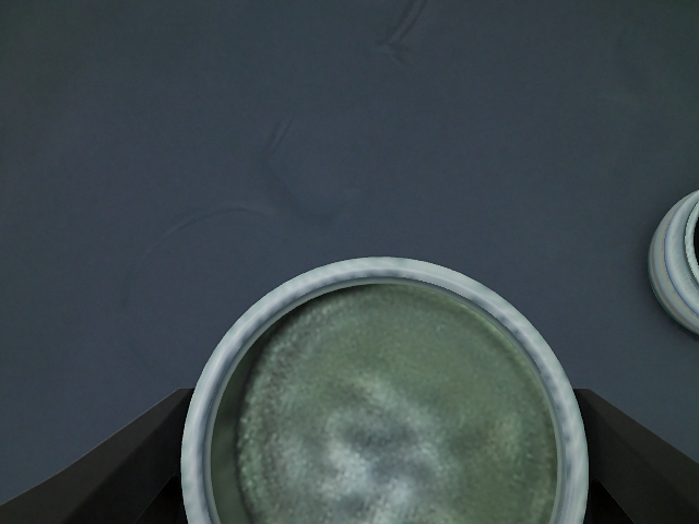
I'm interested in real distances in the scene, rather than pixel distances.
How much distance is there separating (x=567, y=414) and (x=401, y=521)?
2.8cm

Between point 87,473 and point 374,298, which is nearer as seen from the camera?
point 87,473

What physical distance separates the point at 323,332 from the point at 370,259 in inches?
0.54

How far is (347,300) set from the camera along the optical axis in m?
0.102

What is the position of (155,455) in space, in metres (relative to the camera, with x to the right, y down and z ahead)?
(-0.027, 0.027, 0.092)

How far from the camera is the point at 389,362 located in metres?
0.100

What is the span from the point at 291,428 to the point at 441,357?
0.025m

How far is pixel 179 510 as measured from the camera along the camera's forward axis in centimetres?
10.2

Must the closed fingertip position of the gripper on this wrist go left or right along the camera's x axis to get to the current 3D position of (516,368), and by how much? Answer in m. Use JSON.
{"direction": "right", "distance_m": 0.019}

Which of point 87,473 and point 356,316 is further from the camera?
point 356,316

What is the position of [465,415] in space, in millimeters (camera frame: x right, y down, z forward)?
(17, 23, 97)

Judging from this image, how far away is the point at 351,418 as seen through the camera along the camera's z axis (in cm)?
9.8

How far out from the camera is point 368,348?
10.0 cm

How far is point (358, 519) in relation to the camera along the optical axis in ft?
0.308

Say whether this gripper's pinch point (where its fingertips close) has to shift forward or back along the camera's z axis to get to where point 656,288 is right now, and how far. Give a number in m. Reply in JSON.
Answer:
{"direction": "forward", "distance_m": 0.150}

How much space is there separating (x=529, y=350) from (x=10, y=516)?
6.8 cm

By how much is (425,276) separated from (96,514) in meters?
0.053

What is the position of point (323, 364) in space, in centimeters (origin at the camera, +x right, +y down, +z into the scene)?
(-0.4, 1.6, 10.0)

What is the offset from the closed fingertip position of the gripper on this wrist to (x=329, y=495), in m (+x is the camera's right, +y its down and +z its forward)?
(-0.009, 0.007, -0.019)

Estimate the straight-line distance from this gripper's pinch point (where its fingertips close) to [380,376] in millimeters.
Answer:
18

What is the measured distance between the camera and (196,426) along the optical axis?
0.093 metres

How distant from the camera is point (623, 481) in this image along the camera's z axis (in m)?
0.087

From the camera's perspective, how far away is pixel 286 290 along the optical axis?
98 millimetres
